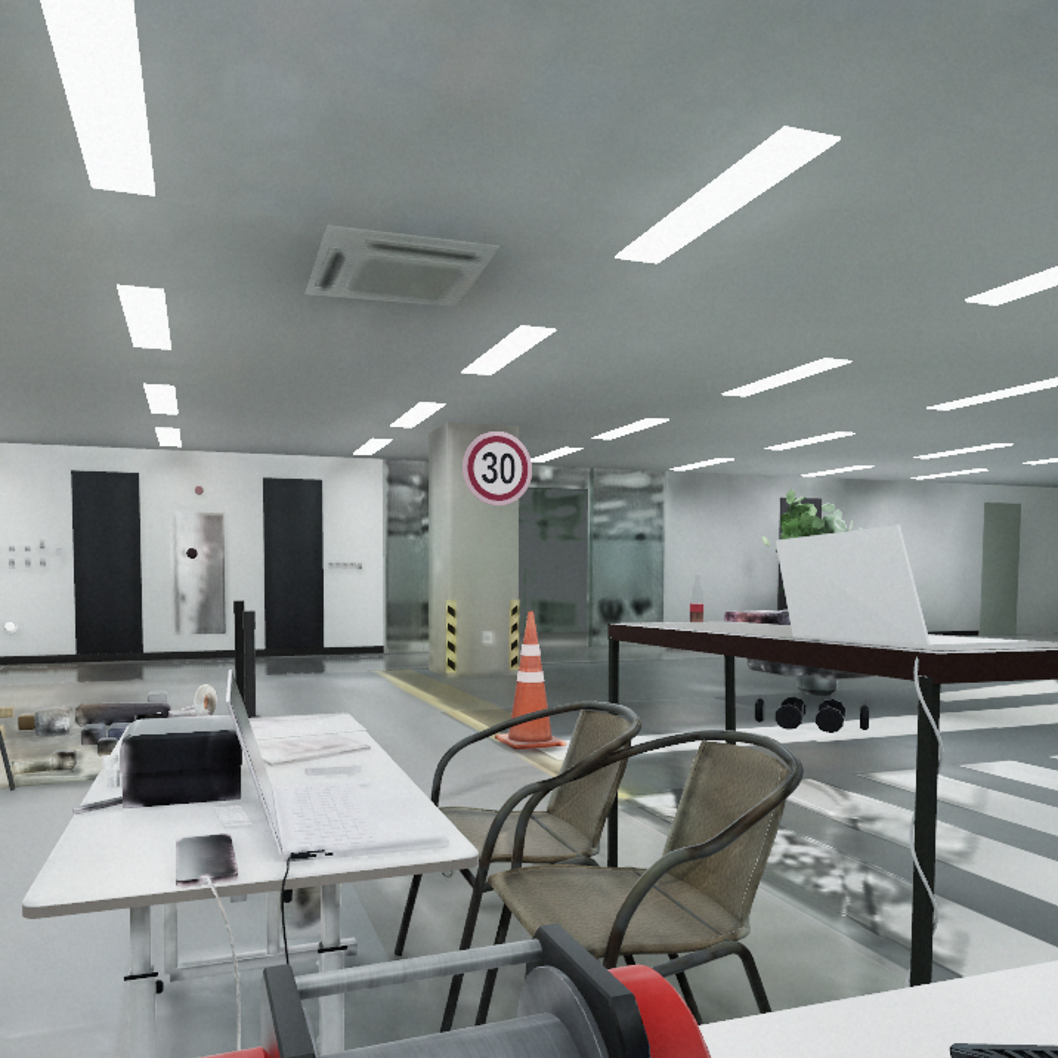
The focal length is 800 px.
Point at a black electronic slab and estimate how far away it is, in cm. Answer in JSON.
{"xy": [191, 850], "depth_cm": 113.1}
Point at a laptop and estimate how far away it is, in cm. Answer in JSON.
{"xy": [297, 811], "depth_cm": 129.7}
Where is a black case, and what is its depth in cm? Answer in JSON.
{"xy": [194, 766], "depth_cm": 138.8}
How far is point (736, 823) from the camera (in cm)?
138.8
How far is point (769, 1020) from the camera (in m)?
0.60
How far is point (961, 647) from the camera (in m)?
1.39
